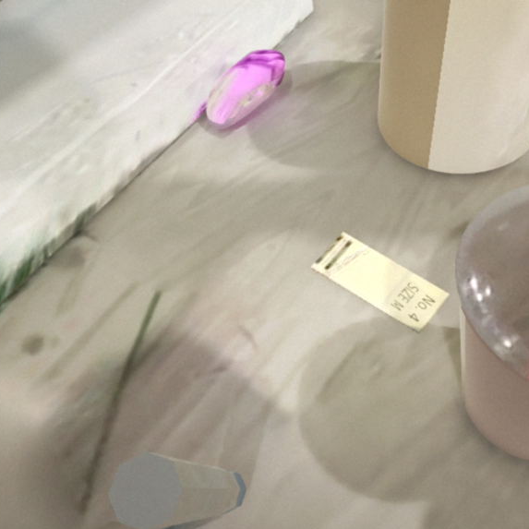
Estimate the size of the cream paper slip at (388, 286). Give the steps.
Physical size: about 9.2 cm
Edge pixels: (327, 249), (433, 313)
Apparent size = sqrt((433 - 327)^2 + (313 - 249)^2) = 124 px
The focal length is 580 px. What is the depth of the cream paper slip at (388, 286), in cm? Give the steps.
Depth = focal length * physical size / apparent size = 580 * 9.2 / 124 = 43.0 cm
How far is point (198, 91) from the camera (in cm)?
51.5
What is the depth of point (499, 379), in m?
0.25
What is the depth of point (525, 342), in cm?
23.2
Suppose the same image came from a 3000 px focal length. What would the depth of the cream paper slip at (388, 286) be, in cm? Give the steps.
Depth = focal length * physical size / apparent size = 3000 * 9.2 / 124 = 222.6 cm
